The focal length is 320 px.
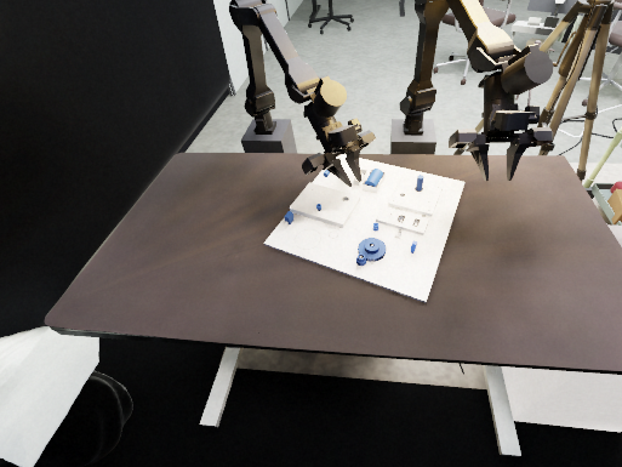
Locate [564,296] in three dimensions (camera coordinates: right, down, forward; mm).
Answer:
(492, 122, 558)

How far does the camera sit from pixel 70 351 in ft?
3.47

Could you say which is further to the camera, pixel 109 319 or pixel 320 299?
pixel 109 319

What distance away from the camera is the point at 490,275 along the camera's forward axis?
61.2 cm

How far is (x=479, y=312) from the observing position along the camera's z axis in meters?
0.57

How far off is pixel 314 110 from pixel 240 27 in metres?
0.30

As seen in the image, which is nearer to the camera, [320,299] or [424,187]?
[320,299]

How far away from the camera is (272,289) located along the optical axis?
675 millimetres

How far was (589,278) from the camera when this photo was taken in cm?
57.2

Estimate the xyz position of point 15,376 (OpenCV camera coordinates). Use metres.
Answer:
(-0.809, 0.396, 1.003)

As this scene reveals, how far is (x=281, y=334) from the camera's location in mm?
607

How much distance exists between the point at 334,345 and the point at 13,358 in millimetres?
1026

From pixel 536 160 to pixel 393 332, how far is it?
668mm

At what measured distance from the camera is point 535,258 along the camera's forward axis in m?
0.62

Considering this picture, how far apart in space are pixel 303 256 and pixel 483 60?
21.09 inches

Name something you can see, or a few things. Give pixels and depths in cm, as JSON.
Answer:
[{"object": "white task board", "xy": [343, 234], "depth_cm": 73.5}, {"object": "white crumpled fabric", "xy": [29, 389], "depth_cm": 97.4}, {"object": "light stand", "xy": [599, 33], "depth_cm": 73.1}]

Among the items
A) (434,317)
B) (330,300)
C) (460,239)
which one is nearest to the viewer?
(434,317)

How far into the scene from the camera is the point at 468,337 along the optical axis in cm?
54.1
